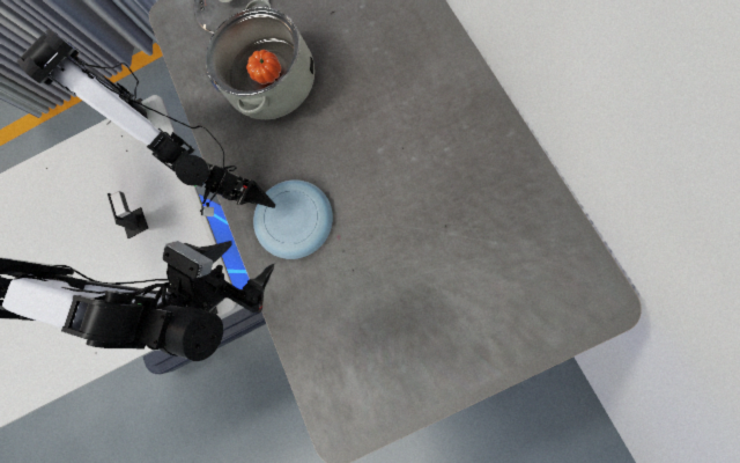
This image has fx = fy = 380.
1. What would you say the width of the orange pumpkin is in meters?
Probably around 0.082 m.
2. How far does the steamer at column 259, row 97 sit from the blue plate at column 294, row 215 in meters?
It comes to 0.288 m.
